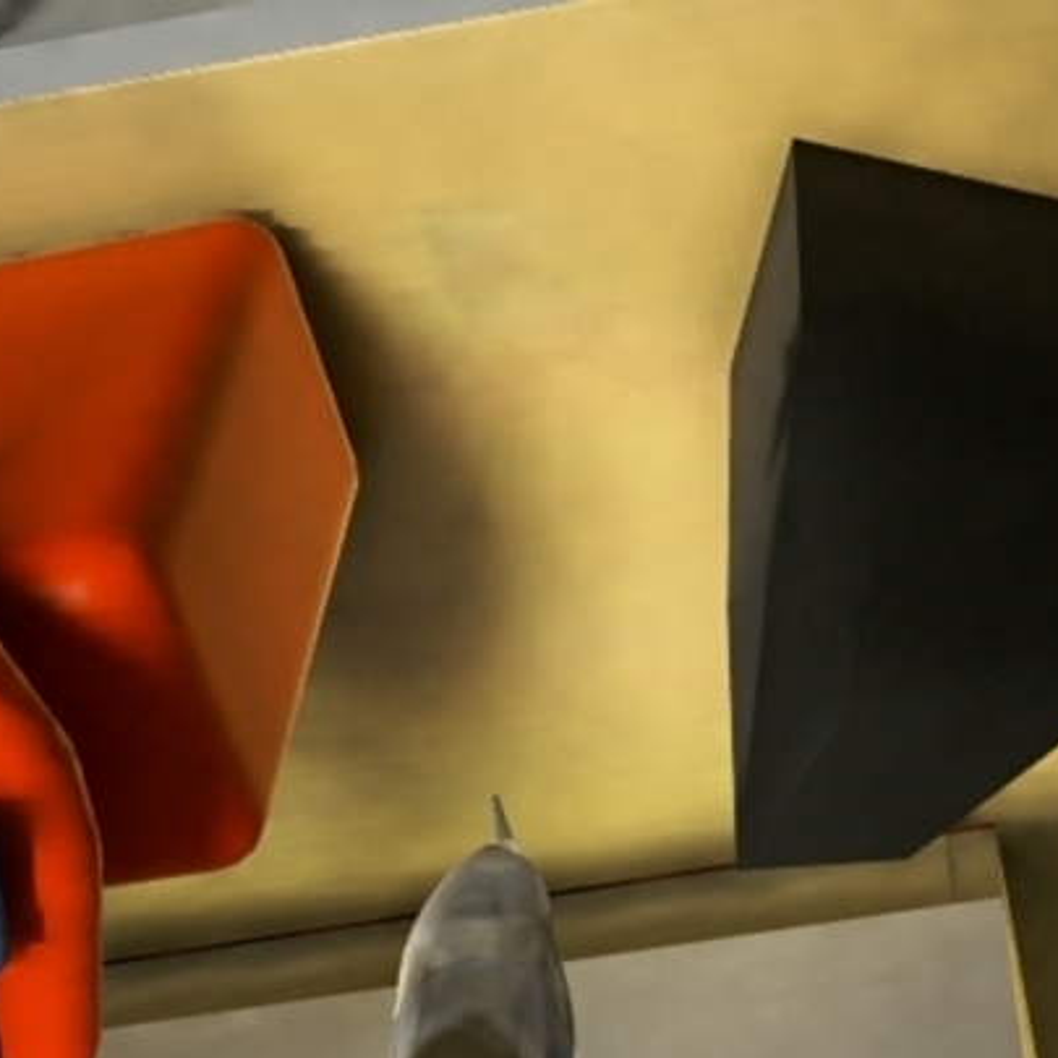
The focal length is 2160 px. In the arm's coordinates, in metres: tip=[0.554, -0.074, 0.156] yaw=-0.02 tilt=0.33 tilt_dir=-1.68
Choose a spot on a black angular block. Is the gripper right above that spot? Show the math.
Black angular block: at (991, 419)
Spot straight below the gripper: (874, 57)
Offset right in the image ≈ 0.013 m
Offset up in the image ≈ -0.021 m
Image right, in the arm's axes = (cos(yaw), sin(yaw)) = (cos(-0.02), sin(-0.02)) = (1.000, -0.020)
Image up, in the arm's axes = (-sin(yaw), cos(yaw)) = (0.020, 1.000)
Move = offset right × image right + offset up × image up = 0.013 × (1.000, -0.020) + (-0.021) × (0.020, 1.000) = (0.013, -0.021) m
New position = tip + move = (0.554, -0.074) + (0.013, -0.021) = (0.567, -0.095) m
Distance to move = √(0.013² + (-0.021)²) = 0.025 m
Lined up (within 0.02 m)? 0.025 ≥ 0.02, so no
